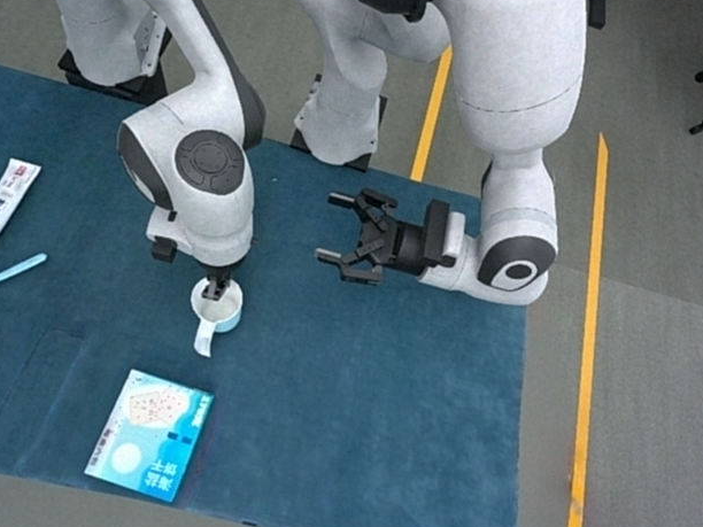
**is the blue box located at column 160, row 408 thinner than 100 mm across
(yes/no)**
No

